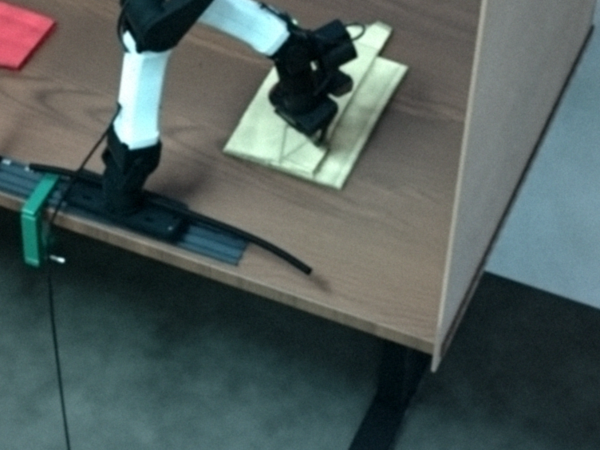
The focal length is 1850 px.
How far is it from point [392, 143] over to point [550, 384] (m)? Leave out the unit. 0.83
Say the depth of point [495, 75]. (Unit: m) Leave out the unit. 2.51
Determine whether point [550, 384] or point [392, 143] is closer to the camera. point [392, 143]
What's the depth to point [585, 405] (m)? Leave out the unit. 3.66
Measure point [471, 374] to point [495, 75], straight line. (Unit: m) Leave out the unit. 1.30
How far is point [225, 137] from me, looking through this camera (m)? Leave out the unit. 3.09
Depth reading at point [471, 374] (m)? Leave out the unit. 3.71
